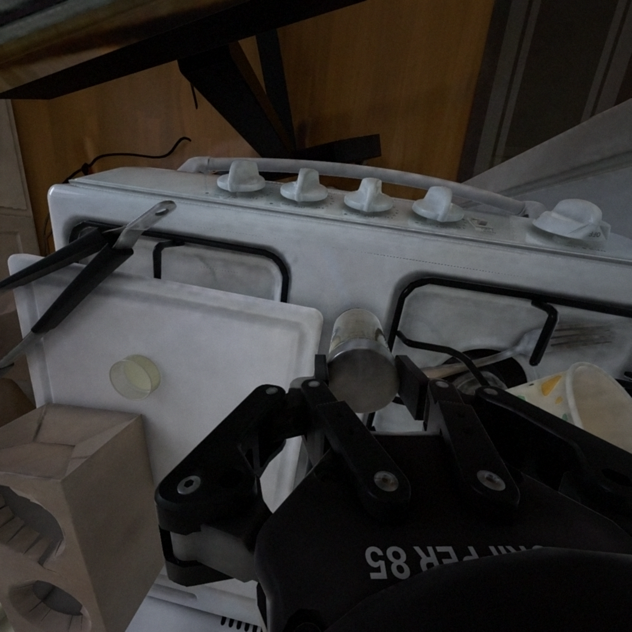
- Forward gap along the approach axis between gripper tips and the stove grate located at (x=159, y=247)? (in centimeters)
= 8.4
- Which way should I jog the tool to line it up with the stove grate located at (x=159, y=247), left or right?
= left
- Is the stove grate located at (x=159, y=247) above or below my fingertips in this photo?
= Above.
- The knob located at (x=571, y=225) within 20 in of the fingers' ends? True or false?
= True.
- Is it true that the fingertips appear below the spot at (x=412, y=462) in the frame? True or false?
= False.
